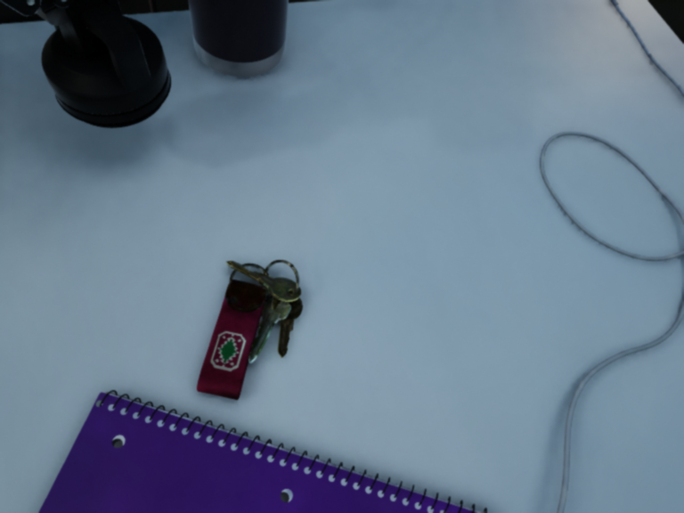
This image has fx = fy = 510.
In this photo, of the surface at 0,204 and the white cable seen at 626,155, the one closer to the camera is the surface at 0,204.
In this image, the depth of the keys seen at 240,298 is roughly 36.4 cm.
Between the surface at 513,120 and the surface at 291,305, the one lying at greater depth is the surface at 513,120.
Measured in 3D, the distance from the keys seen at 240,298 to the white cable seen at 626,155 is 39.3 cm.
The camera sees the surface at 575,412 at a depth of 37.1 cm.
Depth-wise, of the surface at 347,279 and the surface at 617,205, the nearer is the surface at 347,279.
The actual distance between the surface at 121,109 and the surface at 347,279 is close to 19.6 cm.
